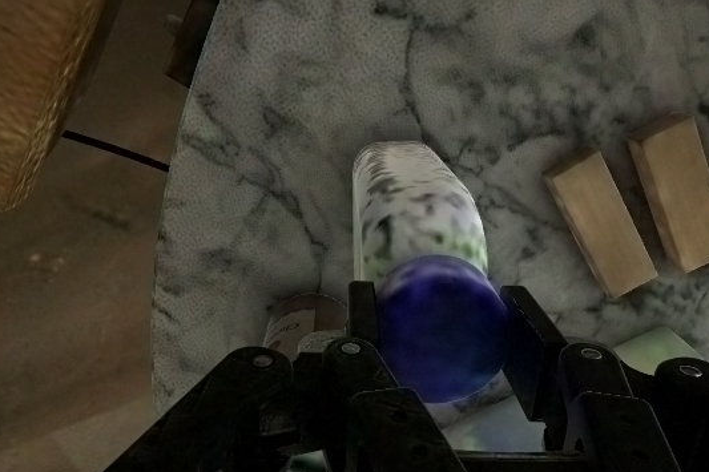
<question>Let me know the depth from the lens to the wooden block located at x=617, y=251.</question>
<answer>0.285m</answer>
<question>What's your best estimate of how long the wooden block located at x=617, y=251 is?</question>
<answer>0.076m</answer>
